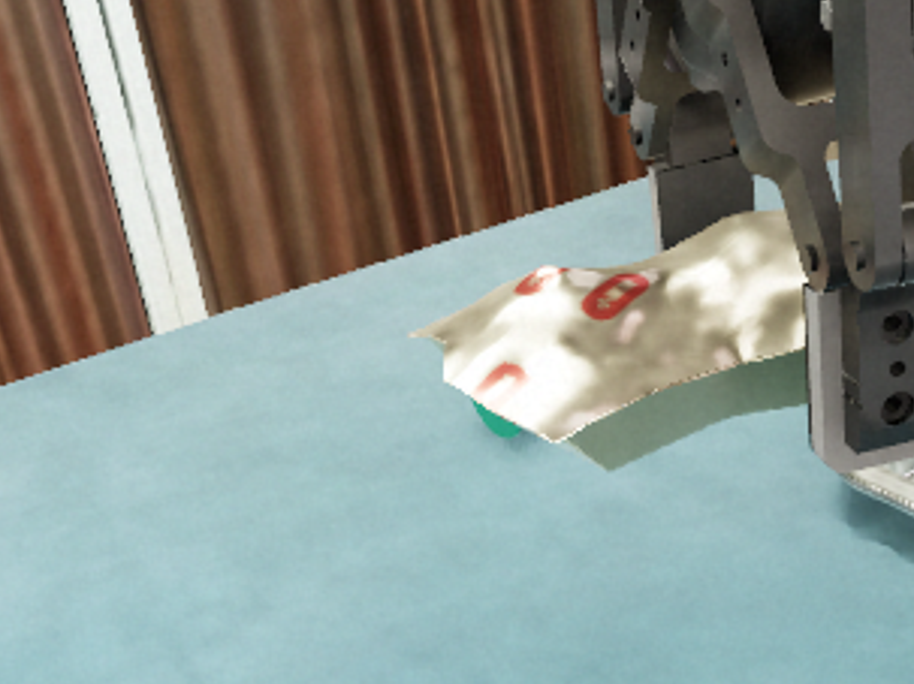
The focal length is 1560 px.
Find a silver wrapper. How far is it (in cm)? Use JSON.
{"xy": [707, 299], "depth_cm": 31.3}
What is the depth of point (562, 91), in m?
0.960
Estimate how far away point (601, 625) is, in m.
0.497
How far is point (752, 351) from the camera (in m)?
0.309
